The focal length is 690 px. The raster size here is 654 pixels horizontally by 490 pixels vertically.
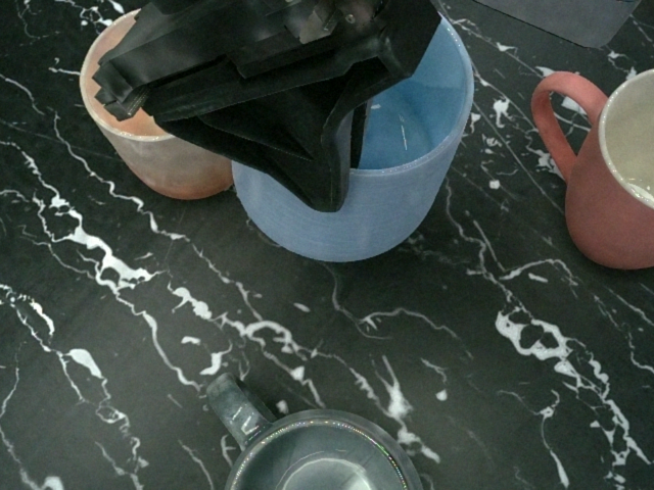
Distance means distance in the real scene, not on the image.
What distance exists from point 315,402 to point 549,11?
305mm

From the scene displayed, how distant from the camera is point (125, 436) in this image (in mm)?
390

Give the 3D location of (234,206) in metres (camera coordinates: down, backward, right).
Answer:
(-0.024, -0.437, -0.059)

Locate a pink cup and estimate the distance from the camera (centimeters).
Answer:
[641, 133], 38.6 centimeters

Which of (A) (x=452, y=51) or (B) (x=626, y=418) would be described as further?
(B) (x=626, y=418)

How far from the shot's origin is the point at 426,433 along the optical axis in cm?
38.2

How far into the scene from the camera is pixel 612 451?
374mm

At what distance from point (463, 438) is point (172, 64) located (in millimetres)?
279

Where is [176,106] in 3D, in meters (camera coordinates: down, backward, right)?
(-0.042, -0.205, -0.045)

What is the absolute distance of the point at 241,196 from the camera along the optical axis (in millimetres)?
322

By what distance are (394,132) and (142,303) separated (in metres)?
0.187

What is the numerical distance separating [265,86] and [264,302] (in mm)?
248

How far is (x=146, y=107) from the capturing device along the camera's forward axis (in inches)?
8.40

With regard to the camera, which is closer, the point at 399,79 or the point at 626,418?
the point at 399,79

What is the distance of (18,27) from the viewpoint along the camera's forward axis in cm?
49.7

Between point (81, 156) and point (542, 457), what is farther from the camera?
point (81, 156)

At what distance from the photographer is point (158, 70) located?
183 millimetres

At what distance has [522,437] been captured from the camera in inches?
14.90
